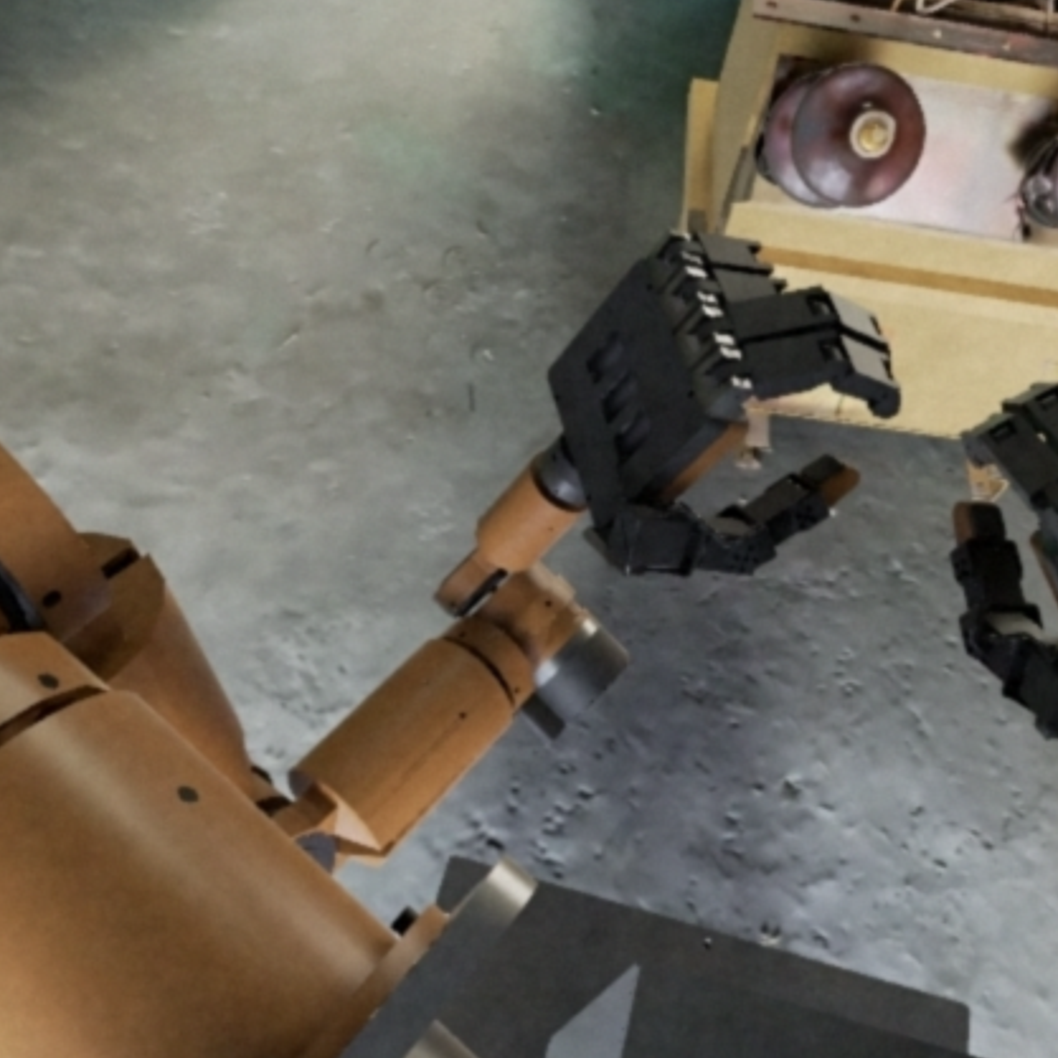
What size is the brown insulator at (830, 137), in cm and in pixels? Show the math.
True size ≈ 17.5 cm
Edges: (763, 137), (925, 137)
Apparent size = 925 - 763 = 162 px
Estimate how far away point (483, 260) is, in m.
2.018
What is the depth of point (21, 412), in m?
1.714
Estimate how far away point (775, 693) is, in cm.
164.2
